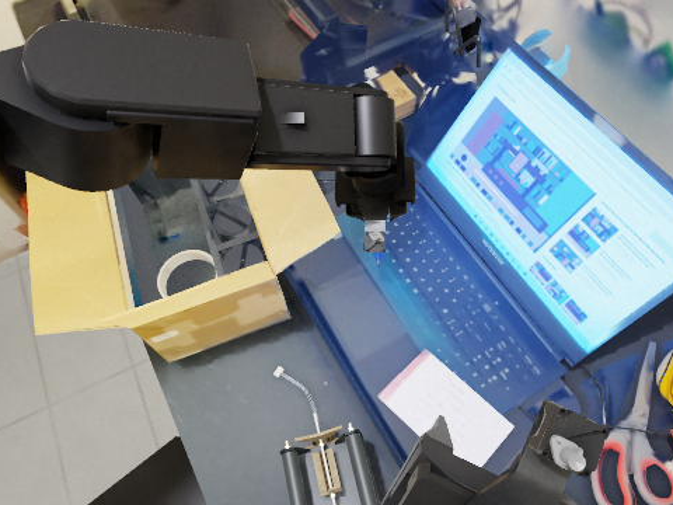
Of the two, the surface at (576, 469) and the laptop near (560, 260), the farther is the laptop near (560, 260).
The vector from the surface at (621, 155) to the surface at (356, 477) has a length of 45.8 cm.
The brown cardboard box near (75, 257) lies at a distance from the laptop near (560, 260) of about 58.7 cm.
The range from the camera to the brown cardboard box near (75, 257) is 62.4 cm.
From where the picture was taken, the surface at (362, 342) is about 67.8 cm away.
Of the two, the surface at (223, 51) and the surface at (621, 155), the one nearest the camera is the surface at (223, 51).
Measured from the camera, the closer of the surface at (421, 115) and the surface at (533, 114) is the surface at (533, 114).
